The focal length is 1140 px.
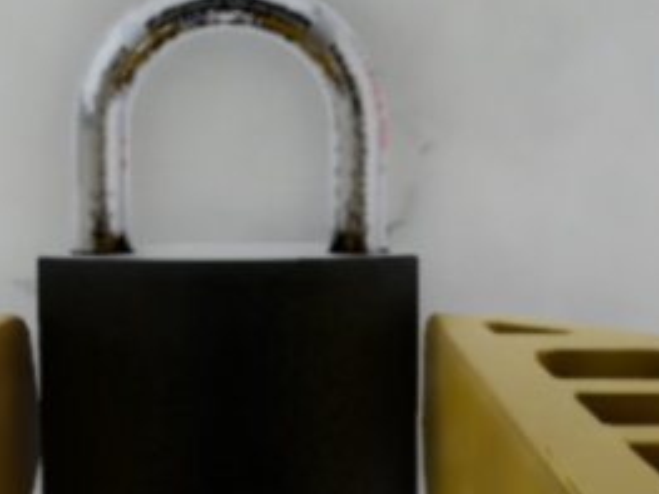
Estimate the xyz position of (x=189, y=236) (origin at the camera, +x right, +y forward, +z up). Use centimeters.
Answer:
(-1.8, 14.4, 0.1)

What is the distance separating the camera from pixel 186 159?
142 mm

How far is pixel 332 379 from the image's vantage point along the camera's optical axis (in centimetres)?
9.4

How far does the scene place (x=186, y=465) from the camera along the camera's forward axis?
0.094 metres

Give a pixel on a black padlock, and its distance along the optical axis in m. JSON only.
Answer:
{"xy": [276, 389], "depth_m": 0.094}

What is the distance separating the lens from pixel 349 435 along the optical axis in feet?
0.312

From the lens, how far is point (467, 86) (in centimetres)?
14.2

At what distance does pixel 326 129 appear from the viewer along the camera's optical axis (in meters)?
0.142

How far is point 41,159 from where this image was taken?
0.142m

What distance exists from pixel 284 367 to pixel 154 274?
0.043 ft

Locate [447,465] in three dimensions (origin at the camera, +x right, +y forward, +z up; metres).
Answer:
(0.009, 0.084, -0.016)

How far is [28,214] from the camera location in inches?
5.64
